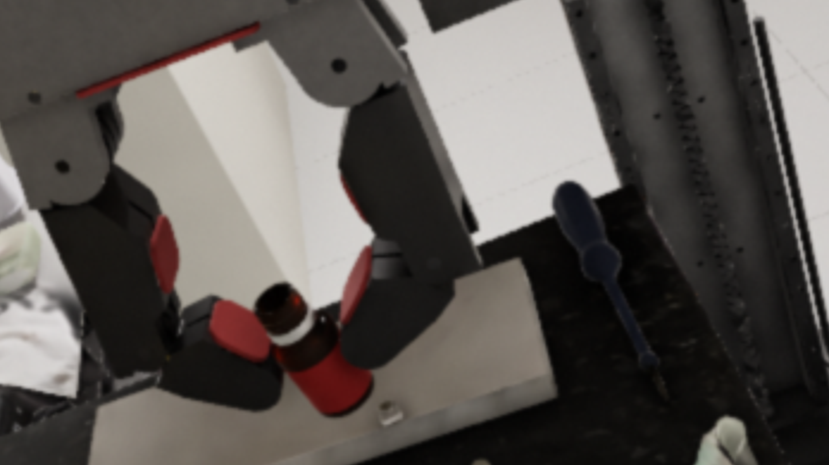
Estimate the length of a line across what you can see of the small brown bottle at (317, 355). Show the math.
Real size: about 6.9 cm
Edges: (266, 291), (359, 407)
Apparent size = sqrt((359 - 266)^2 + (407 - 291)^2) = 149 px
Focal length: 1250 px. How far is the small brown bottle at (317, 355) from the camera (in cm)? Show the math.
Depth = focal length * real size / apparent size = 1250 * 6.9 / 149 = 57.9 cm
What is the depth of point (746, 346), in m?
1.256
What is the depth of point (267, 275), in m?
2.441
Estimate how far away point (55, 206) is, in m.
0.519
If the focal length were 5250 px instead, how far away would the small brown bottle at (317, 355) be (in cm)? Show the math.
Depth = focal length * real size / apparent size = 5250 * 6.9 / 149 = 243.1 cm
